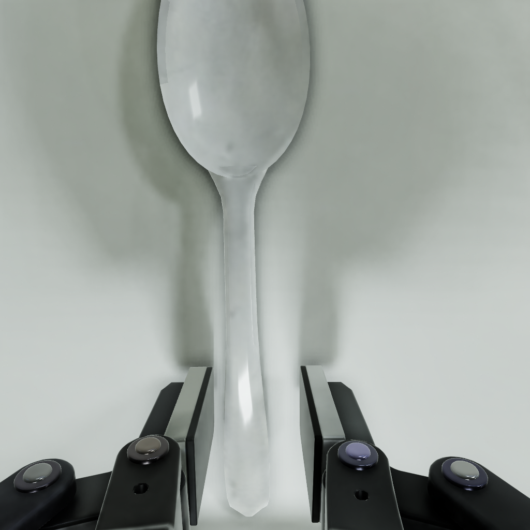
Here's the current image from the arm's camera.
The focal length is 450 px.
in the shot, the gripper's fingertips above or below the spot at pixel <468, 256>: below
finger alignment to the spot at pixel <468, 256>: right 6.2 cm, up 4.0 cm
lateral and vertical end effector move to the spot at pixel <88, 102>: left 4.5 cm, up 8.3 cm
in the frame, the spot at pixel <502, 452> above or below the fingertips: below
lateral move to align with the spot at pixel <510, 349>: right 7.8 cm
